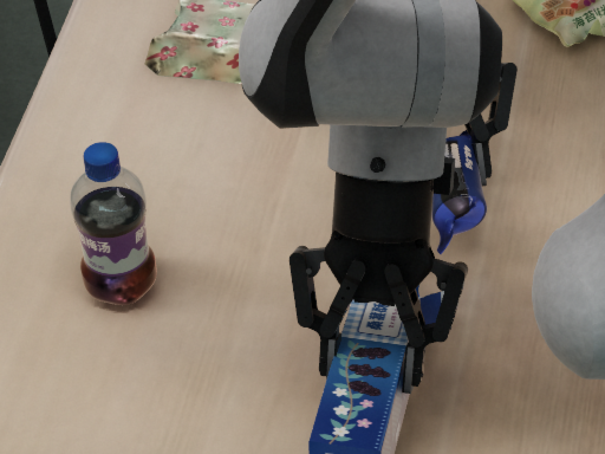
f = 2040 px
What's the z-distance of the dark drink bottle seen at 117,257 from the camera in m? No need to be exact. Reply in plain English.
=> Around 1.7m.
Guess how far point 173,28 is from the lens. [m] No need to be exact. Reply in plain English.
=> Point 173,28 sits about 1.9m away.
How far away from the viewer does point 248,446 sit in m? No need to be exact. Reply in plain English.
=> I'd estimate 1.6m.
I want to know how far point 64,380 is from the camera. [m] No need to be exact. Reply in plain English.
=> About 1.7m from the camera.
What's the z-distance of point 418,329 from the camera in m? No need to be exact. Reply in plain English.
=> Roughly 1.6m from the viewpoint.
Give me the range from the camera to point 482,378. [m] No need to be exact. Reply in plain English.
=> It's about 1.7m away.
